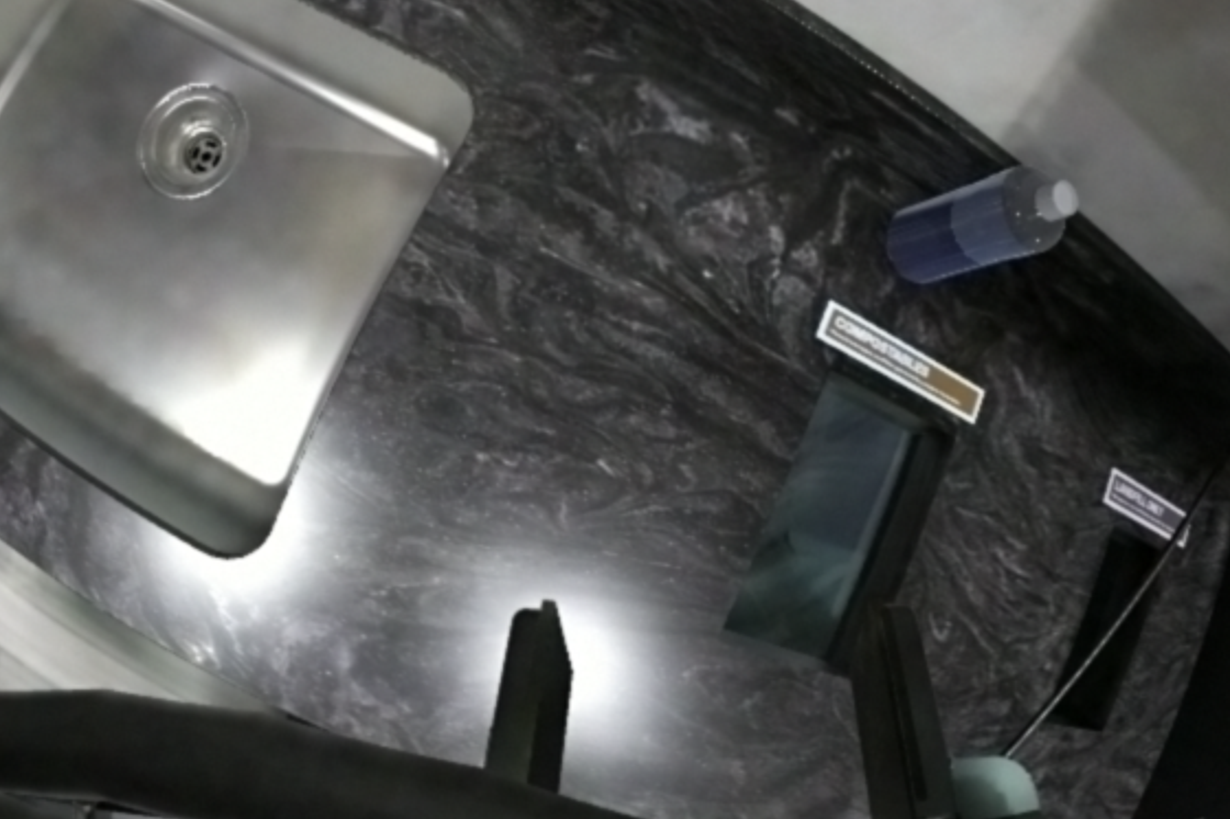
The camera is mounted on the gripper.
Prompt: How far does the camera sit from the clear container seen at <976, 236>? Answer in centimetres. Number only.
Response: 49.3

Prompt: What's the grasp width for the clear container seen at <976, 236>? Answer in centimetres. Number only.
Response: 6.1

